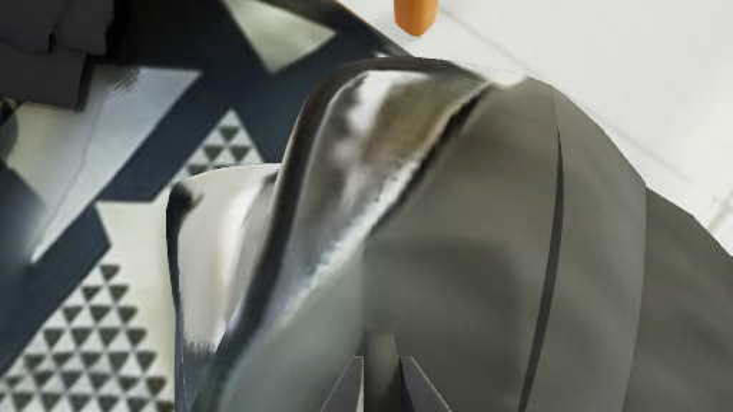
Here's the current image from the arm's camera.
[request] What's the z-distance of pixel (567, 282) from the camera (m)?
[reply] 0.141 m
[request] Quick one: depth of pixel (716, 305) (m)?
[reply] 0.214 m
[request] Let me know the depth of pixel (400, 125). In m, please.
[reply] 0.142 m
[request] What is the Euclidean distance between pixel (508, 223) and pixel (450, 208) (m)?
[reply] 0.020 m
